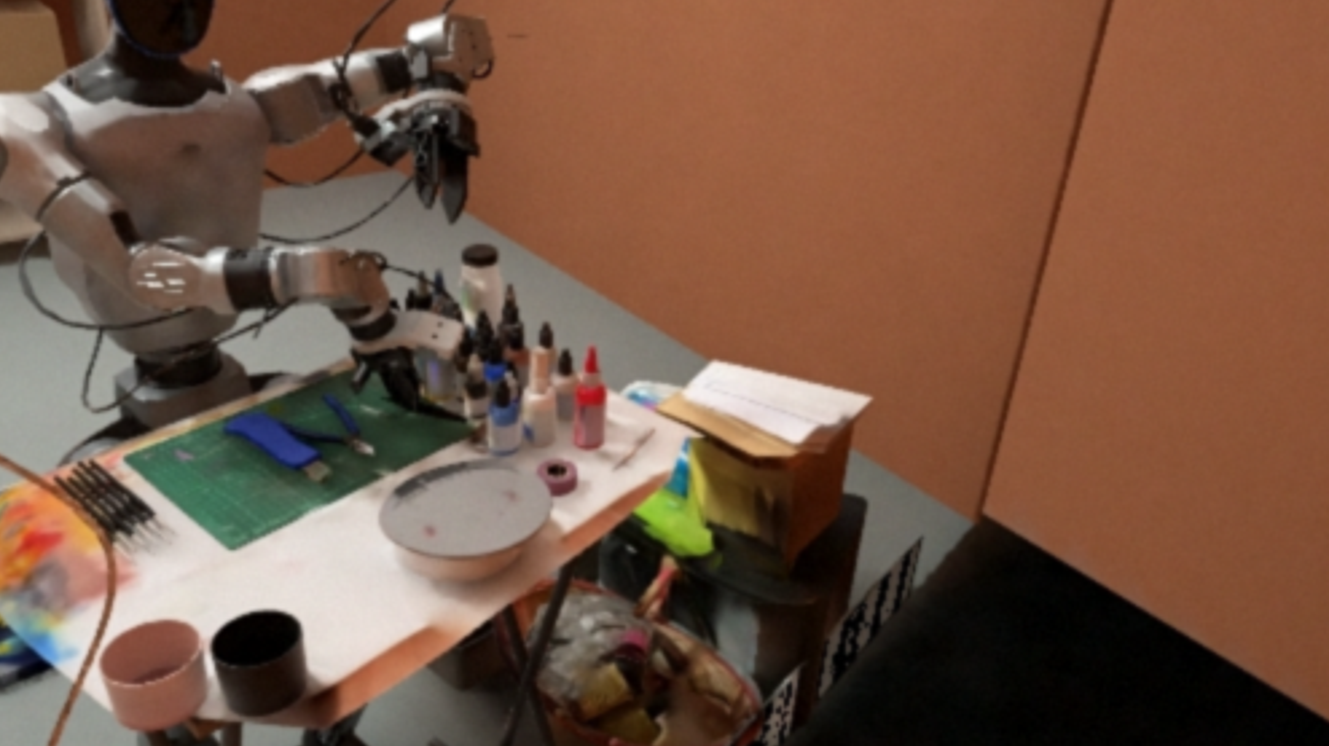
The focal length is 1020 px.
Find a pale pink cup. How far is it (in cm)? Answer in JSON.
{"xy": [154, 672], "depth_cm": 82.5}
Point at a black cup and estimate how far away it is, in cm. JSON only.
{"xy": [269, 656], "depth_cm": 84.6}
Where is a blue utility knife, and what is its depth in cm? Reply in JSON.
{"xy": [264, 438], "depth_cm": 110.1}
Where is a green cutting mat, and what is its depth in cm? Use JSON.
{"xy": [229, 508], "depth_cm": 101.7}
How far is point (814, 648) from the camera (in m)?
1.694
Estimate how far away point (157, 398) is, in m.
1.194
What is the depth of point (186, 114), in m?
1.048
